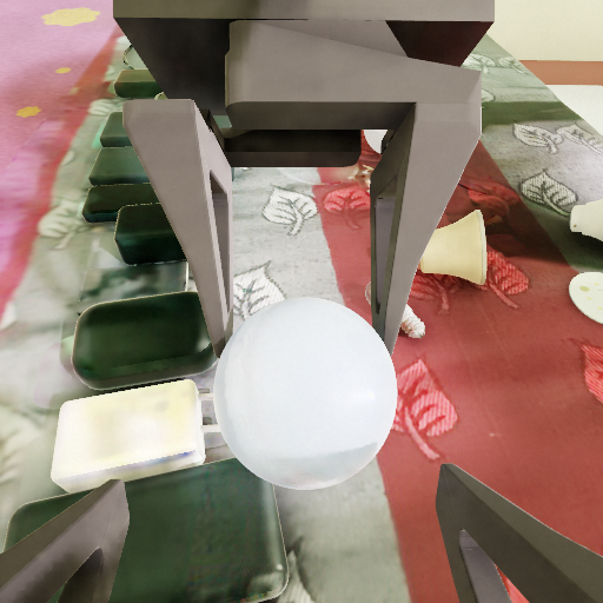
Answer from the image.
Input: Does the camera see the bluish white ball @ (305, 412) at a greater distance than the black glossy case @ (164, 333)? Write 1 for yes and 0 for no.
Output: 0
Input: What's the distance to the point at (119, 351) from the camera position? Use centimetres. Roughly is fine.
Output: It's 25 cm away.
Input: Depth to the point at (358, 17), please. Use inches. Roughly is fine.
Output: Approximately 5 in.
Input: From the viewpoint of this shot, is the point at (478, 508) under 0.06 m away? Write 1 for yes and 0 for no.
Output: 0
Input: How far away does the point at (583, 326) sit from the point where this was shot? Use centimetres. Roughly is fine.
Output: Close to 31 cm.
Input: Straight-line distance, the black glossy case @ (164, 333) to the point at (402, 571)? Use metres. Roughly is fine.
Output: Estimated: 0.18 m.
